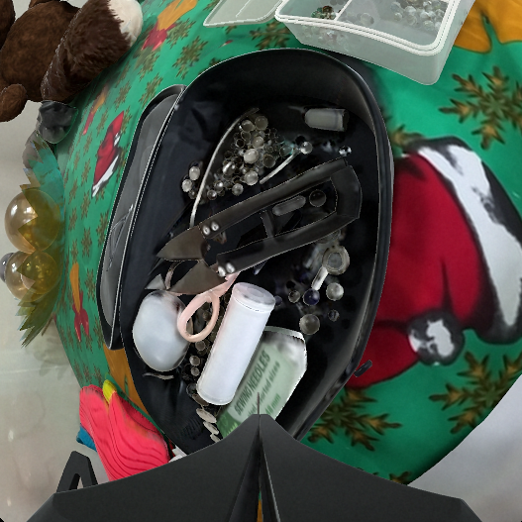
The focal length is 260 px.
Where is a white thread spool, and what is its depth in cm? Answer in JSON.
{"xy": [255, 307], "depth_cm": 9.9}
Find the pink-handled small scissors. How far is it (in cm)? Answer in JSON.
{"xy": [217, 292], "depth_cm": 11.2}
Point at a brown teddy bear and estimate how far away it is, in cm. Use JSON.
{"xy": [67, 56], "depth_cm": 26.7}
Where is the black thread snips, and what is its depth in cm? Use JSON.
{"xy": [175, 249], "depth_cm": 12.3}
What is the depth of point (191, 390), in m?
0.135
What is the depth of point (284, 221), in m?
0.107
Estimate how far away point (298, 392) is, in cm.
10.8
